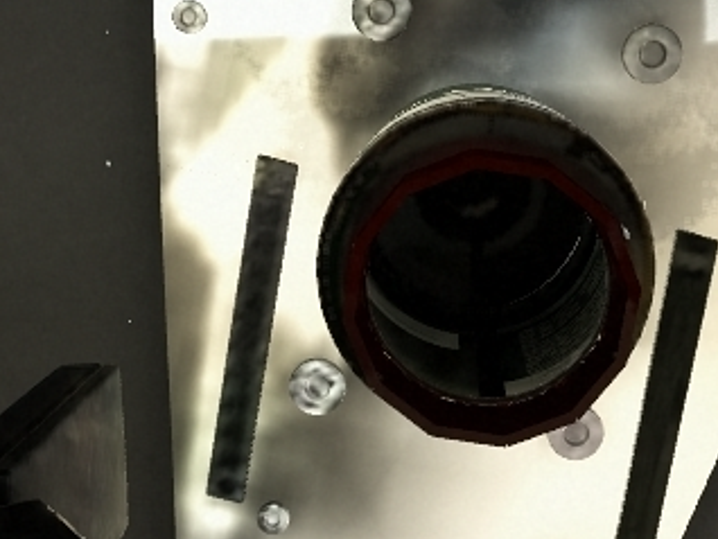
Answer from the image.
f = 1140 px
- Camera distance of the surface at 168,163? (Unit: m) Digits only.
= 0.300
- depth from camera for the surface at 226,332
(Unit: m) Digits only.
= 0.307
- What's the depth of the surface at 371,52 in this frame? (Unit: m) Digits only.
= 0.290
- Say the depth of the surface at 592,23. (Unit: m) Digits only.
= 0.284
- Depth of the surface at 312,109 from the viewer? (Unit: m) Digits only.
= 0.294
- Depth estimate for the surface at 305,235, please. (Unit: m) Digits only.
= 0.301
- What's the z-distance of the surface at 344,48 from the camera? (Unit: m) Digits only.
= 0.290
